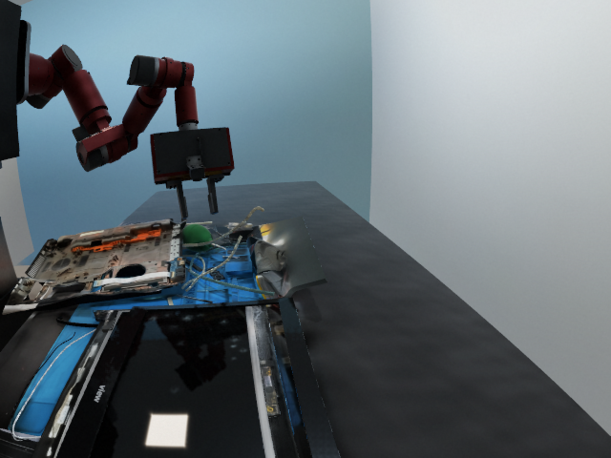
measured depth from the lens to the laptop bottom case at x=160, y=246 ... 22.6 in
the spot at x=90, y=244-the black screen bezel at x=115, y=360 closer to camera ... the black screen bezel at x=115, y=360
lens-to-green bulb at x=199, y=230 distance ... 23.7 in
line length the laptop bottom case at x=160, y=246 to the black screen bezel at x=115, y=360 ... 12.6 in
